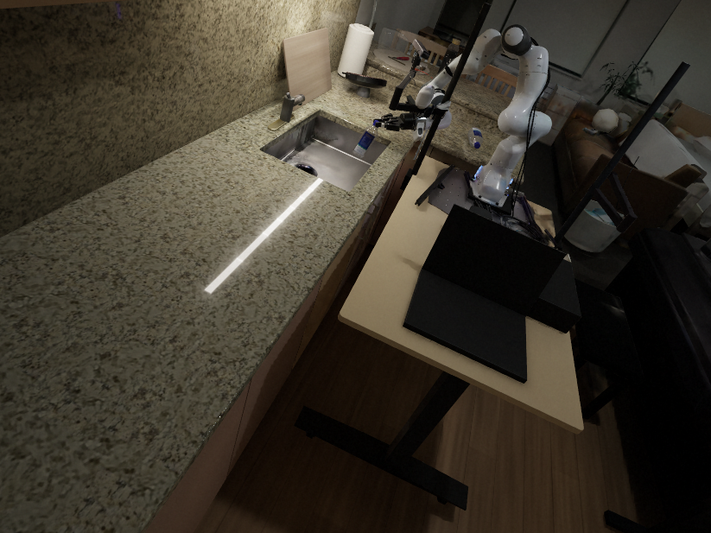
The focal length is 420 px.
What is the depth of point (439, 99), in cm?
182.5
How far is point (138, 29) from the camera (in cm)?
103.5
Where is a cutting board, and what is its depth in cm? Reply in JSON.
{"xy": [309, 47], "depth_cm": 195.1}
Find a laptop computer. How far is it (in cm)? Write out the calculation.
Pixel: (474, 295)
Edge pixels: (460, 354), (515, 231)
Apparent span = √((515 - 460)² + (354 - 231)²) = 135 px
Physical span ≈ 39.8 cm
Distance from the camera = focal length × physical span / apparent span = 420 × 39.8 / 135 = 123.8 cm
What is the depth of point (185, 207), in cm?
119.3
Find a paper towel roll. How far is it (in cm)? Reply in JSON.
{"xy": [357, 40], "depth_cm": 231.1}
